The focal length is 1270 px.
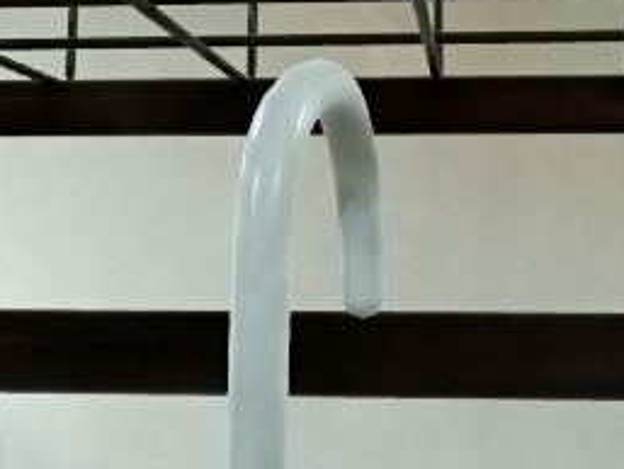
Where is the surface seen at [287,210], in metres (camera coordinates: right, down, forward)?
(-0.003, -0.003, 0.141)

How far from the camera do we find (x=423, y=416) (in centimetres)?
196.4

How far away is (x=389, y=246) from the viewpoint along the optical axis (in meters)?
1.979

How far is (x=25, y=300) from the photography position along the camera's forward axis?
205.7cm

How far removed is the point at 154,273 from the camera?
2.029 metres

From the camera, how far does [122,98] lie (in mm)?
360

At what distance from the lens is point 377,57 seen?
1990 millimetres

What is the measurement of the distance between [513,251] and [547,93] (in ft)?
5.338

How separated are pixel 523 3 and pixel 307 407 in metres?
0.711

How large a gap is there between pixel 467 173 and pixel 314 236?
0.846 feet

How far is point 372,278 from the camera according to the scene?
186 millimetres

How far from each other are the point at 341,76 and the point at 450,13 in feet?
6.091

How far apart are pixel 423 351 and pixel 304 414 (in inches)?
69.50

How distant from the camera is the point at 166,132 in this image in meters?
0.363

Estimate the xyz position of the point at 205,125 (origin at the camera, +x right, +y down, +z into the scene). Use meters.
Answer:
(-0.030, -0.031, 0.359)

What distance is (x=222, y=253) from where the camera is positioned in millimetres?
2015

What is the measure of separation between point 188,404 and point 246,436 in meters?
1.901

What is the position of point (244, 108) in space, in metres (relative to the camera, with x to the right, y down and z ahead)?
(-0.019, -0.035, 0.355)
